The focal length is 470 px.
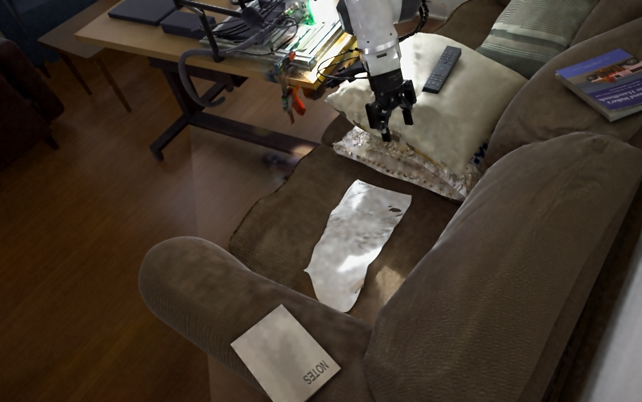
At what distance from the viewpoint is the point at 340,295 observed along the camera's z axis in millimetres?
1224

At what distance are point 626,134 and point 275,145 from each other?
5.079ft

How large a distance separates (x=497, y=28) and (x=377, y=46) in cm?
96.7

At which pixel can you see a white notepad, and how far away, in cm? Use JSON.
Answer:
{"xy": [271, 357], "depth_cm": 88.3}

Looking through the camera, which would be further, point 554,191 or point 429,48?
point 429,48

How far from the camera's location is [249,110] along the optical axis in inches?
103.10

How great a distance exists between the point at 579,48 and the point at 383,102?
610mm

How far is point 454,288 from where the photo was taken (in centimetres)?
76.1

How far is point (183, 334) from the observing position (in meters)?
1.05

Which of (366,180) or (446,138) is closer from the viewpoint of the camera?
(446,138)

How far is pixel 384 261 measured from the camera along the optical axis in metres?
1.26

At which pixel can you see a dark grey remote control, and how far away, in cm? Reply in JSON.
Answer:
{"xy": [447, 55], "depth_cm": 129.9}

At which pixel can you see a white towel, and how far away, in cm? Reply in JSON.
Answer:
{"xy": [351, 241], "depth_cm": 131.9}

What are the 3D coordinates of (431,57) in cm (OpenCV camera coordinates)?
(31.1, -40.6, 132.5)

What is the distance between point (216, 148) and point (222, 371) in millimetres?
1203

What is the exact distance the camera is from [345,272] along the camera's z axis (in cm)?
126.1

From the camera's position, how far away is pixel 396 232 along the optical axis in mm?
1319

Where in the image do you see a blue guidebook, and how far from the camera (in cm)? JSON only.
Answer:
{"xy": [603, 78], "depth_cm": 104.4}

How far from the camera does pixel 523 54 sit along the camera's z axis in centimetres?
162.0

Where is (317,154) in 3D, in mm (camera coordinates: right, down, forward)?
(-11, -158, 1581)

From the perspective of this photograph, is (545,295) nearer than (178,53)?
Yes
